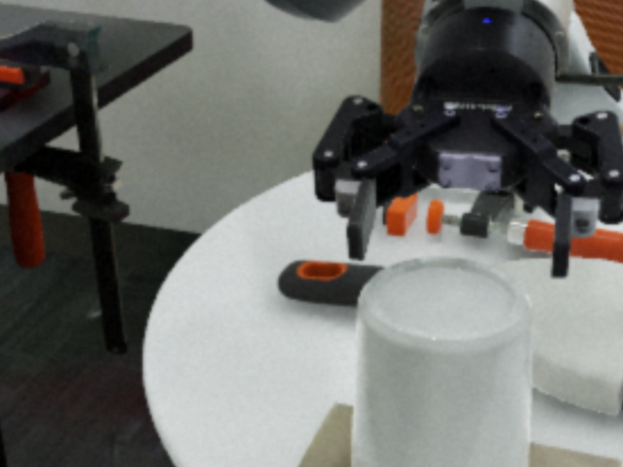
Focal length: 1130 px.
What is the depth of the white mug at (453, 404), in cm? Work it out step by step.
Physical size ≈ 8.5 cm
Edges: (353, 400), (529, 408)
Size in pixels = √((529 − 353)² + (408 − 400)²) = 176 px
Depth = focal length × physical size ÷ size in pixels = 1130 × 8.5 ÷ 176 = 54.6 cm
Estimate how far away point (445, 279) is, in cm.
55.7
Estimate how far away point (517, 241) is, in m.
0.821
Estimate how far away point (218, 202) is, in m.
2.212
